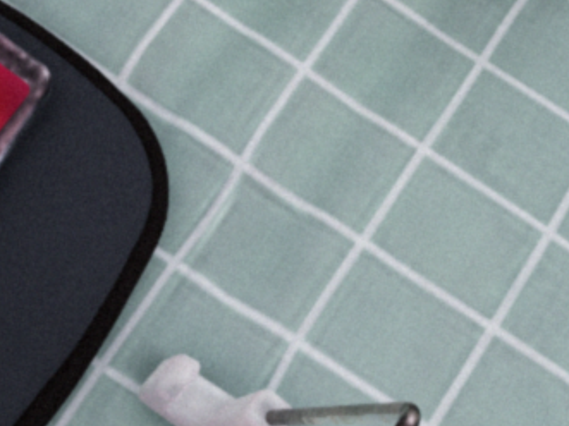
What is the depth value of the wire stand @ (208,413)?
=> The depth is 18.7 in.
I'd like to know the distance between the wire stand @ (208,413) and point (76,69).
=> Estimated: 4.5 in.
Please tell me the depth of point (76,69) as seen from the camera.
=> Somewhere near 20.2 in.
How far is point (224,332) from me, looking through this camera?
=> Approximately 19.6 in.
